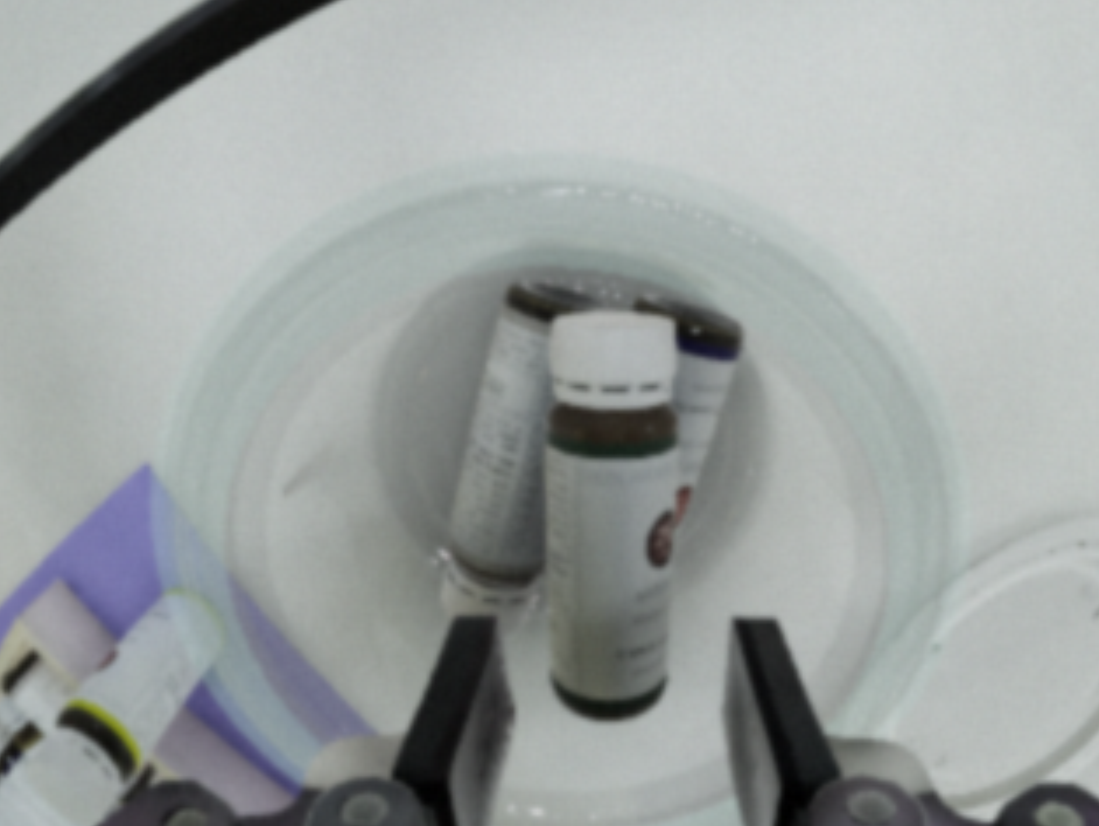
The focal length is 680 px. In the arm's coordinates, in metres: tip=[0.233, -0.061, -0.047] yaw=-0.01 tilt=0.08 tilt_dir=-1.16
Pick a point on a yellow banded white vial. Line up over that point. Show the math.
Yellow banded white vial: pixel (117, 701)
Where the gripper would land: (619, 606)
Offset right in the image ≈ -0.121 m
Offset up in the image ≈ -0.032 m
Image right, in the arm's axes = (cos(yaw), sin(yaw)) = (cos(-0.01), sin(-0.01)) = (1.000, -0.010)
Image up, in the arm's axes = (-sin(yaw), cos(yaw)) = (0.010, 1.000)
Move = offset right × image right + offset up × image up = -0.121 × (1.000, -0.010) + (-0.032) × (0.010, 1.000) = (-0.121, -0.031) m
Target = tip + move = (0.233, -0.061) + (-0.121, -0.031) = (0.112, -0.092) m
Distance to move = √((-0.121)² + (-0.031)²) = 0.125 m
Lined up to begin with (within 0.02 m)? 0.125 ≥ 0.02, so no
